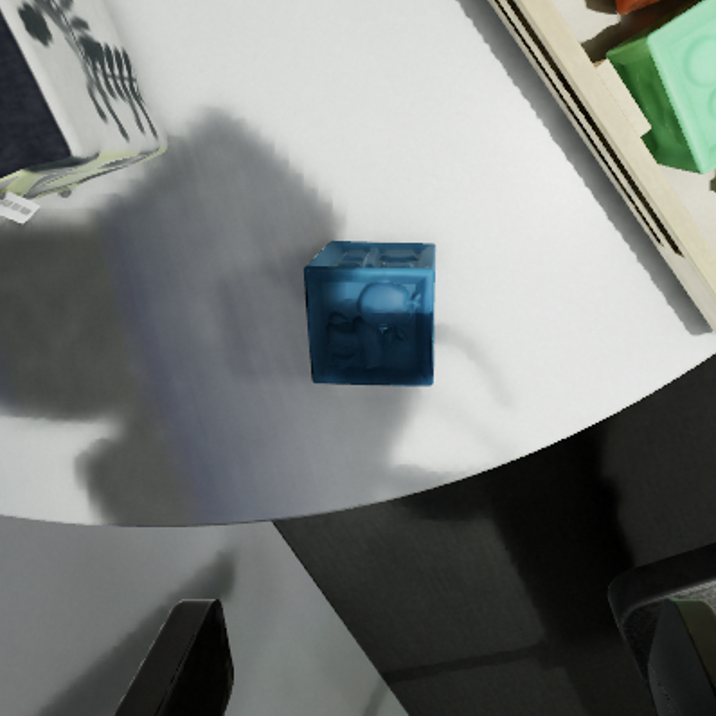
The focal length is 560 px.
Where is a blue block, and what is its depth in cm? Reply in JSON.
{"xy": [349, 299], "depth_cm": 23.7}
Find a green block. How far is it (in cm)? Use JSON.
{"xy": [707, 112], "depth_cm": 20.7}
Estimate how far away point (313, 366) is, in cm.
24.4
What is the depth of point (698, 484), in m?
1.213
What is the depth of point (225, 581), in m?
1.010
